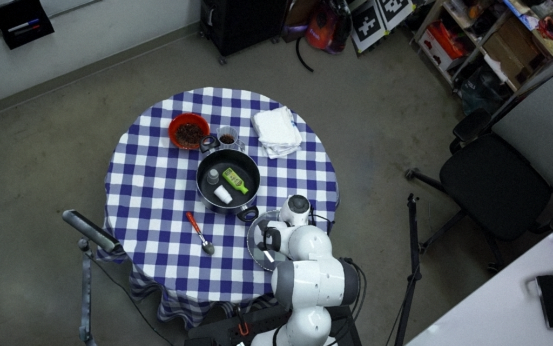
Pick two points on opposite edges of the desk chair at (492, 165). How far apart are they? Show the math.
Actual span ≈ 63.3 cm
Endpoints: (471, 112), (521, 235)
Span in pixels = √((521 − 471)² + (235 − 112)²) = 133 px
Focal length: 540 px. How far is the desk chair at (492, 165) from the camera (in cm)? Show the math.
Depth = focal length × actual span ÷ span in pixels = 540 × 63.3 ÷ 133 = 257.0 cm
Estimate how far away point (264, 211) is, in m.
2.138
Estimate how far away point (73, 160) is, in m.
2.885
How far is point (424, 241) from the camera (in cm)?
298.3
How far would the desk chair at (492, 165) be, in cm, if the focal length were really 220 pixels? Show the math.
Depth = focal length × actual span ÷ span in pixels = 220 × 63.3 ÷ 133 = 104.7 cm
